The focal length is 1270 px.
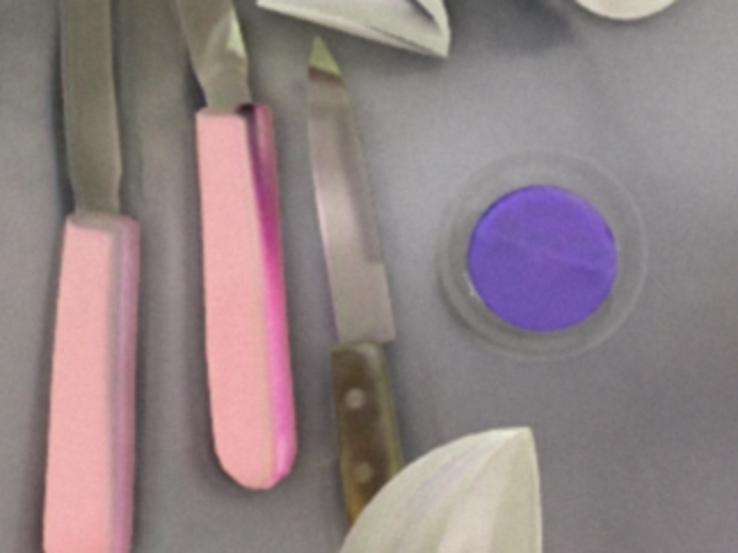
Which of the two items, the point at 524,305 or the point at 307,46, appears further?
the point at 307,46

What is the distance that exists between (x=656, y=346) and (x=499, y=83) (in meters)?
0.09

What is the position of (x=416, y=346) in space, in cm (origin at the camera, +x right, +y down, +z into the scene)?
(1.4, 2.0, 37.4)

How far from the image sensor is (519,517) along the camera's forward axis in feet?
0.52

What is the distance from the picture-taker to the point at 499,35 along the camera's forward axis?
360 millimetres

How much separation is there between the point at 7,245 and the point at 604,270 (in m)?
0.18

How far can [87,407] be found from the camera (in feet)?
1.23

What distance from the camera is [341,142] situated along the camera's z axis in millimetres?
367

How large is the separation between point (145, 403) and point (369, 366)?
73 millimetres

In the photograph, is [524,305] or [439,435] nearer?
[524,305]

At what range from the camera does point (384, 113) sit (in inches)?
14.47

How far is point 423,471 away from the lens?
16.1 cm

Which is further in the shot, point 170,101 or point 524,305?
point 170,101

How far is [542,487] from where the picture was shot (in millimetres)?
373

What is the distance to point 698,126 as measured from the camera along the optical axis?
1.165 feet

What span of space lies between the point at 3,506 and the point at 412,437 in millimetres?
131

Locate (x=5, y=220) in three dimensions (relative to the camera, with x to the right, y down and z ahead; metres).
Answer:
(-0.111, -0.017, 0.388)
